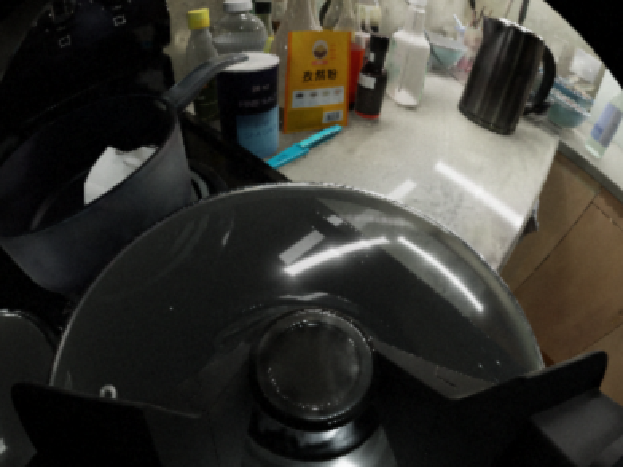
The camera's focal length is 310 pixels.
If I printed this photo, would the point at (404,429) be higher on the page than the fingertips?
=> No.
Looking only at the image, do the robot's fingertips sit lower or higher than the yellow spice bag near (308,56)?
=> The robot's fingertips are lower in the image.
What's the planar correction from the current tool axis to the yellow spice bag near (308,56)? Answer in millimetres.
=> Move 29 mm right and 266 mm up to align with the yellow spice bag near (308,56).
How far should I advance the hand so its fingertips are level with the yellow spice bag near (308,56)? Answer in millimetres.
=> The yellow spice bag near (308,56): 326 mm.
